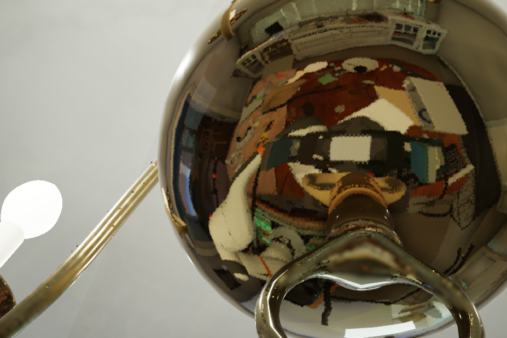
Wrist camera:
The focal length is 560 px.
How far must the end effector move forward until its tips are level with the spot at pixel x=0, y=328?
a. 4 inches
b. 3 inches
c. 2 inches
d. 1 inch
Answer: a
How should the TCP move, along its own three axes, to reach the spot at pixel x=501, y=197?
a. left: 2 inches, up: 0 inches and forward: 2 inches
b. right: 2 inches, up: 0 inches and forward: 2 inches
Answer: b
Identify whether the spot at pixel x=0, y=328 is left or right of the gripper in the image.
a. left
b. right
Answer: a
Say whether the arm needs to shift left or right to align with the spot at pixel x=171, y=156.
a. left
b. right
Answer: a
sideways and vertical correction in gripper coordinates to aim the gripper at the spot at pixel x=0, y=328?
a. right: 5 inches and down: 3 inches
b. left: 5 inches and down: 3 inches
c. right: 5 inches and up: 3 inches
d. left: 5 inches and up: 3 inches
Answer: b
